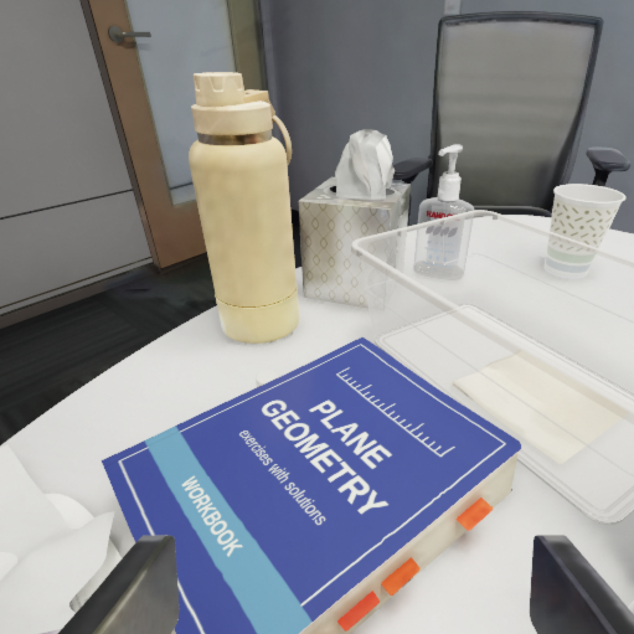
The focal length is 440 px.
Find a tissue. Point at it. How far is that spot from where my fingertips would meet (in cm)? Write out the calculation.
Where the fingertips would meet: at (354, 546), depth ≈ 11.0 cm
Tissue: at (371, 171), depth ≈ 52.1 cm
Ahead = object depth - fingertip depth = 52.1 - 11.0 = 41.1 cm
Right of the fingertips ≈ 2.2 cm
Down from the fingertips ≈ -26.0 cm
Distance = √(ahead² + right² + down²) = √(41.1² + 2.2² + (-26.0)²) = 48.7 cm
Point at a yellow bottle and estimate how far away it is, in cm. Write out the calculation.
Position in the image: (252, 233)
Opposite edges: (235, 135), (253, 343)
Apparent size = √((253 - 235)² + (343 - 135)²) = 209 px
True size ≈ 20.8 cm
Distance from the camera = focal length × true size / apparent size = 440 × 20.8 / 209 = 43.8 cm
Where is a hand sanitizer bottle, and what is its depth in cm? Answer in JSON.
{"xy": [450, 192], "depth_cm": 56.0}
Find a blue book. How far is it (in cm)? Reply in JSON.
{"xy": [272, 530], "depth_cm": 25.7}
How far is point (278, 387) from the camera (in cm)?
36.7
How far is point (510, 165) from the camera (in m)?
1.47
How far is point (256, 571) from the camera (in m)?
0.24
